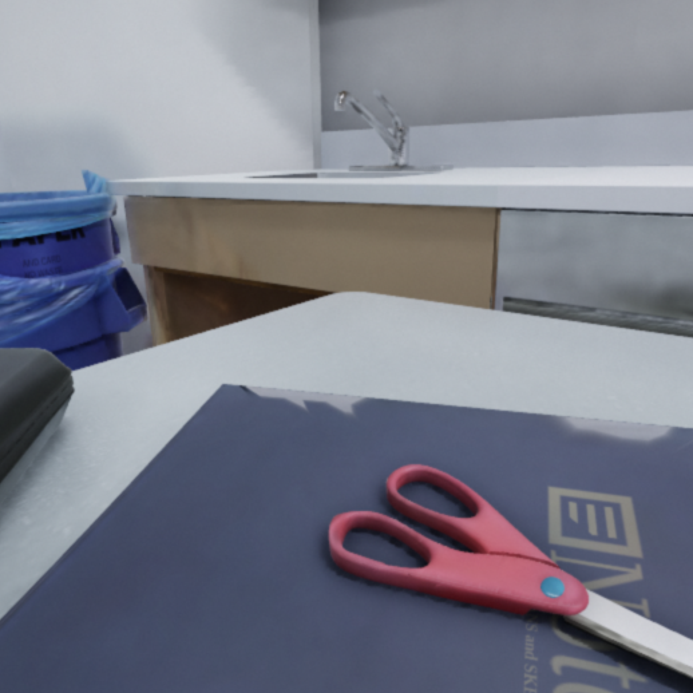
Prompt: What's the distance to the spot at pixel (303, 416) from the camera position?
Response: approximately 0.344 metres

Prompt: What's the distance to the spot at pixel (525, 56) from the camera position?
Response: approximately 1.412 metres

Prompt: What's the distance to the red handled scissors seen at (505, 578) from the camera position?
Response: approximately 0.218 metres

